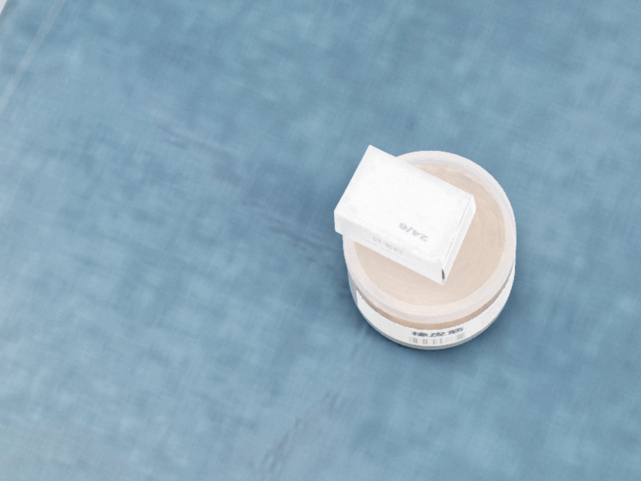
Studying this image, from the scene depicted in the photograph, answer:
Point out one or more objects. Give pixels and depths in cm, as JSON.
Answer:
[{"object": "small white box", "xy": [381, 214], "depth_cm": 166.7}]

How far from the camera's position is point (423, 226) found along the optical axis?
1664mm

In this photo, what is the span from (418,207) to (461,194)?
2.1cm

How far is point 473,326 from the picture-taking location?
1724mm

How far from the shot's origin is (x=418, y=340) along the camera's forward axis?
68.07 inches

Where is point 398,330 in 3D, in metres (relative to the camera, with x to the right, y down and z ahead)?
(0.038, 0.044, 1.722)

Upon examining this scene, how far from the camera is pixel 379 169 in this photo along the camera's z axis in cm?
167.3

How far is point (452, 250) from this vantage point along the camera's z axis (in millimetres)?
1666

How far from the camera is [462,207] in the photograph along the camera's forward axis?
1666 mm

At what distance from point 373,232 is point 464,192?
4.7 cm

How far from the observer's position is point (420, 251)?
5.450 feet

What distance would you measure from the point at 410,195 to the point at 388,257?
0.038 m

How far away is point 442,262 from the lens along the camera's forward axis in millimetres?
1659

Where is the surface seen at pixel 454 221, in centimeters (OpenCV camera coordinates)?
(6.3, -0.9, 166.4)
